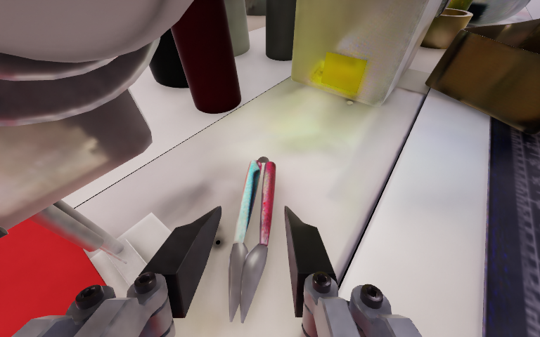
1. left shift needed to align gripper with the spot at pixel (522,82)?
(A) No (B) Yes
A
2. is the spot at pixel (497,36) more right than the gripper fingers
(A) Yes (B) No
A
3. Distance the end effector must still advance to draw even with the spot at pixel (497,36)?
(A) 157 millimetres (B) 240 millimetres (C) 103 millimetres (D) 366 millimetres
A
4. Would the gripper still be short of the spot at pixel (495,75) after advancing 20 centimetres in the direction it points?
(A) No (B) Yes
A
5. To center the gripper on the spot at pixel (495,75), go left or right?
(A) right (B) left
A
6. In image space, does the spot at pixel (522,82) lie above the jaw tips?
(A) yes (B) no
A
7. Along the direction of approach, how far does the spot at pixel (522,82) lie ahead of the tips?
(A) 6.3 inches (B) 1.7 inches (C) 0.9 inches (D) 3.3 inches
D
